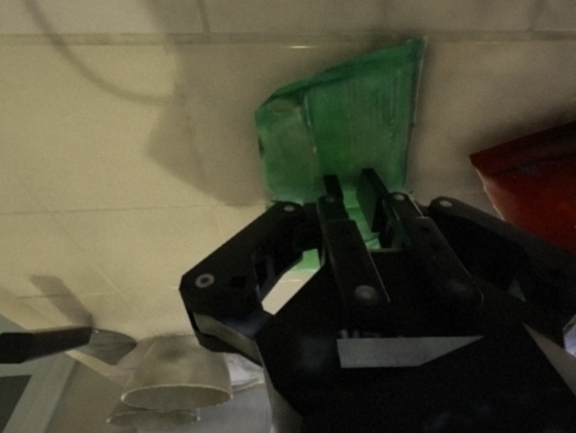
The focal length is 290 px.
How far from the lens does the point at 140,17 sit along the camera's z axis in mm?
125

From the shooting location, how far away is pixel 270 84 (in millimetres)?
147

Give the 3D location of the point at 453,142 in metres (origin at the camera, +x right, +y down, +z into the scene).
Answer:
(0.105, -0.047, 0.176)

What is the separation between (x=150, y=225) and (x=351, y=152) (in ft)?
0.526

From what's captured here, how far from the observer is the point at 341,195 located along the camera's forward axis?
5.23 inches

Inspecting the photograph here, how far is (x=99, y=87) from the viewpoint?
14.6 cm

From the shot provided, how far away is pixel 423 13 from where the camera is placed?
12.6 centimetres

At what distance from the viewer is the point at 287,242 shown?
0.124 m

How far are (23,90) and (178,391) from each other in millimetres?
408

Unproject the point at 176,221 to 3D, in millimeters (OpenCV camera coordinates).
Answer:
(-83, 4, 219)

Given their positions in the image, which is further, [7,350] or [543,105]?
[7,350]

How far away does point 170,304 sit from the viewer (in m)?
0.312

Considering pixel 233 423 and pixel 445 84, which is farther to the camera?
pixel 233 423

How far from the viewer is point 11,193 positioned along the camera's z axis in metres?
0.194

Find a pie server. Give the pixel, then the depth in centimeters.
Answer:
[64,339], 26.7 centimeters

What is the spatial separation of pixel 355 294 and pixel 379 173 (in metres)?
0.105

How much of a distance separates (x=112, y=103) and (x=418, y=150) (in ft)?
0.582

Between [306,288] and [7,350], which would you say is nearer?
[306,288]
